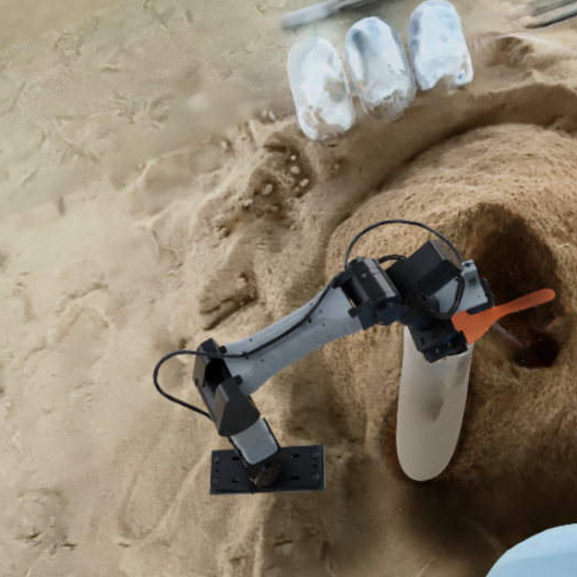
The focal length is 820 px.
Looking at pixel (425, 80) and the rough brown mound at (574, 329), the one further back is pixel (425, 80).
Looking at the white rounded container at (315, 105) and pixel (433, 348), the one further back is the white rounded container at (315, 105).
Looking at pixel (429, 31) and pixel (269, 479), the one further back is pixel (429, 31).
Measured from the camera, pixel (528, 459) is 1.45 m away.
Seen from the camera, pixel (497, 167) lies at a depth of 1.60 m.
